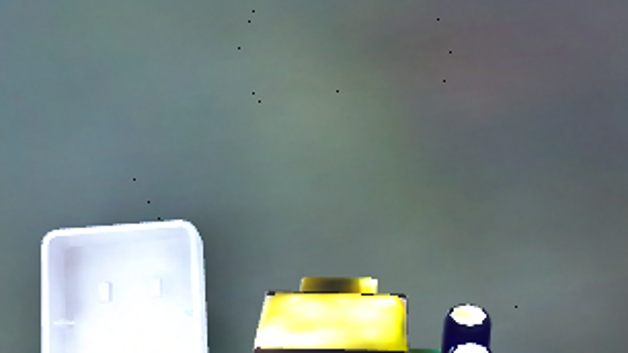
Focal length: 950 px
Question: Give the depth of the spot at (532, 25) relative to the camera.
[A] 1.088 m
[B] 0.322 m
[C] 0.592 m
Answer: [B]

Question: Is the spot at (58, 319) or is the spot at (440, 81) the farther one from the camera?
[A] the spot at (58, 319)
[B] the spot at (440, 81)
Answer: [B]

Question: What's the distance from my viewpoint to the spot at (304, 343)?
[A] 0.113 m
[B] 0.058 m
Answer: [A]

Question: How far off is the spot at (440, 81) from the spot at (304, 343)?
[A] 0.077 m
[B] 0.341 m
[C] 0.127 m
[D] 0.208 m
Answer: [D]

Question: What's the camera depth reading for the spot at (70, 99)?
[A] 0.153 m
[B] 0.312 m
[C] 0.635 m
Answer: [B]

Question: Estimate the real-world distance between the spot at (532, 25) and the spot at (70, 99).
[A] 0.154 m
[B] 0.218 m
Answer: [A]

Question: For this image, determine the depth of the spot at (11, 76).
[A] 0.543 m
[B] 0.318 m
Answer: [B]

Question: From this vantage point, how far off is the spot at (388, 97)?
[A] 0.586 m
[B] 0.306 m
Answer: [B]

